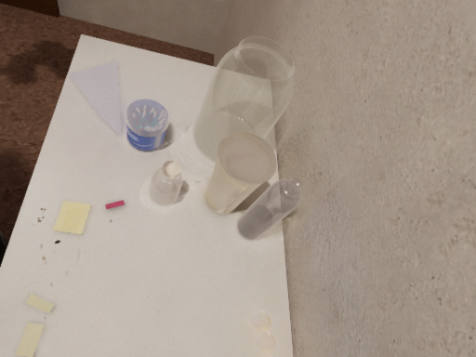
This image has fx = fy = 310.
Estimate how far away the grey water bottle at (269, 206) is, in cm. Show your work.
True size ≈ 5.2 cm
Opposite edges: (259, 196), (282, 219)
Apparent size = √((282 − 259)² + (219 − 196)²) = 33 px
Depth = focal length × true size ÷ apparent size = 310 × 5.2 ÷ 33 = 48.8 cm
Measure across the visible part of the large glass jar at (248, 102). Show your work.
True size ≈ 13.7 cm
Opposite edges: (209, 83), (278, 118)
Apparent size = √((278 − 209)² + (118 − 83)²) = 77 px
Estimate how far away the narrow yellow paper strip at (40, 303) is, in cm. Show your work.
True size ≈ 3.8 cm
Opposite edges: (27, 298), (51, 309)
Apparent size = √((51 − 27)² + (309 − 298)²) = 26 px
Depth = focal length × true size ÷ apparent size = 310 × 3.8 ÷ 26 = 45.3 cm
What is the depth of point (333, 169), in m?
0.480
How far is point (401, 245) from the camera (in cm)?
33.0
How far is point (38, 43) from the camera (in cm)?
164.1
